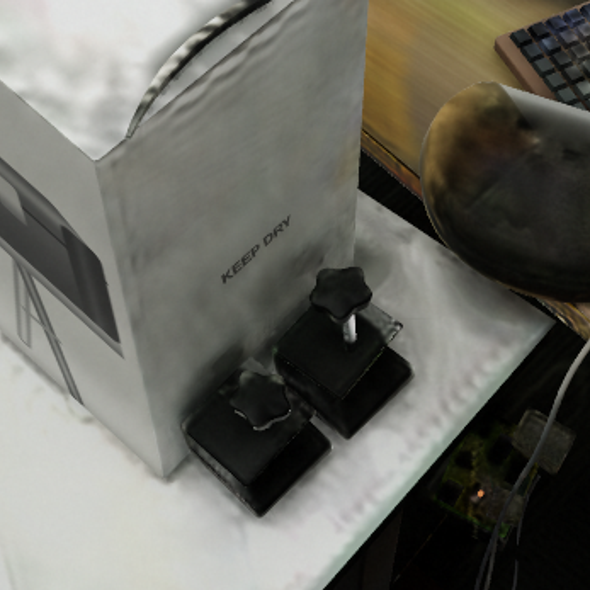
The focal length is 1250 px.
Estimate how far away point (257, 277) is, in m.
0.95
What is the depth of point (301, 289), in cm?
103.5
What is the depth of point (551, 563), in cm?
166.7
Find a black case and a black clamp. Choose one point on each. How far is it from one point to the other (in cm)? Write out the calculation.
Black case: pixel (521, 220), depth ≈ 96.0 cm
Black clamp: pixel (323, 351), depth ≈ 101.9 cm
Gap in the image plane ≈ 18.3 cm
Depth gap = 101.9 − 96.0 = 5.9 cm
Distance = √(gap in the image plane² + depth gap²) = √(18.3² + 5.9²) = 19.2 cm
